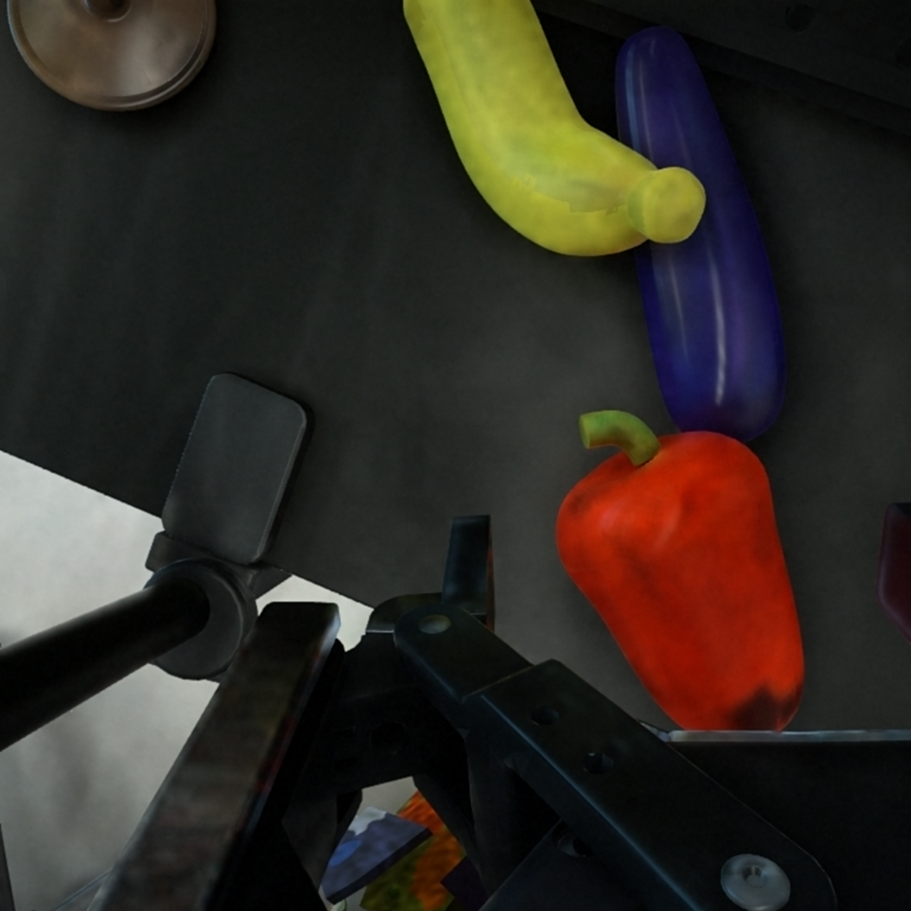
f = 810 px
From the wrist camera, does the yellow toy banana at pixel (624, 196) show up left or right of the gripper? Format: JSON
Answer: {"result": "left"}
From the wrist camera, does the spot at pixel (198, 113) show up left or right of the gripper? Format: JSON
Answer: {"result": "left"}
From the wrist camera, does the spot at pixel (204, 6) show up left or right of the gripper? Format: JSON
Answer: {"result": "left"}
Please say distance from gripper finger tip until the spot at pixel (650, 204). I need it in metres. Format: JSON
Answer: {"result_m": 0.06}
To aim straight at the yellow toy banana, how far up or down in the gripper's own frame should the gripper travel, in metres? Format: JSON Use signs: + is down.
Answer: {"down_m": -0.06}
